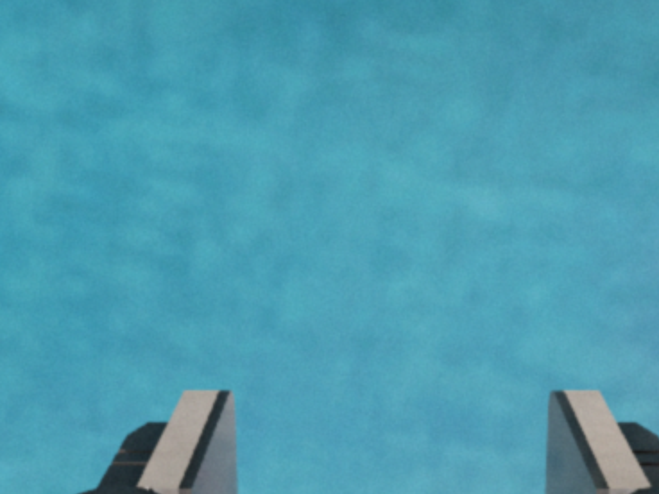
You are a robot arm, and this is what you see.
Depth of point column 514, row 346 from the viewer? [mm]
The depth is 411 millimetres.
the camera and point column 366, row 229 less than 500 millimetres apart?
yes
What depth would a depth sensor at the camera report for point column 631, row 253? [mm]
The depth is 397 millimetres.
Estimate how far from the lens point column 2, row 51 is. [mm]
374 millimetres, roughly.
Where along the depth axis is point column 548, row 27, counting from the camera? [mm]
It's 368 millimetres away.
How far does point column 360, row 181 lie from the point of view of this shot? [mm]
The depth is 388 millimetres.
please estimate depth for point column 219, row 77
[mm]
The depth is 376 millimetres.
